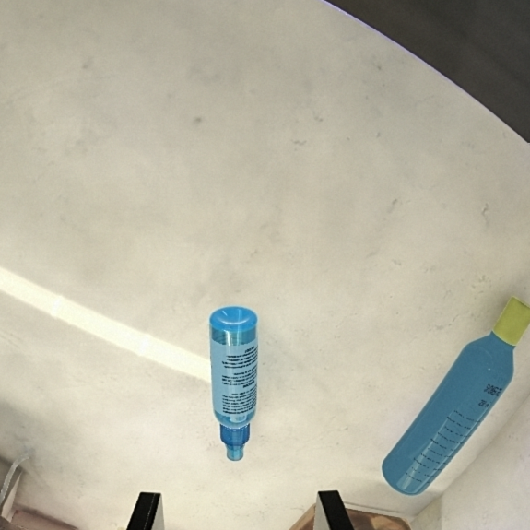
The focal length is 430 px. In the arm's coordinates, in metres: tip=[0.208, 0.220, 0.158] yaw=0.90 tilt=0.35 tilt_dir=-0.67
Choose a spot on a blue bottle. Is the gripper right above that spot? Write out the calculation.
Blue bottle: at (230, 323)
Where the gripper would land: (233, 301)
Gap right in the picture ≈ -0.002 m
Gap up in the picture ≈ -0.003 m
Picture right, in the arm's axes = (cos(yaw), sin(yaw)) = (cos(0.90), sin(0.90)) = (0.622, 0.783)
Picture up, in the arm's axes = (-sin(yaw), cos(yaw)) = (-0.783, 0.622)
Move = gap right × picture right + gap up × picture up = -0.002 × (0.622, 0.783) + (-0.003) × (-0.783, 0.622) = (0.001, -0.003) m
Goal = tip + move = (0.208, 0.220) + (0.001, -0.003) = (0.209, 0.217) m
Distance to move = √(0.001² + (-0.003)²) = 0.003 m
Lined up (within 0.02 m)? 0.003 < 0.02, so yes
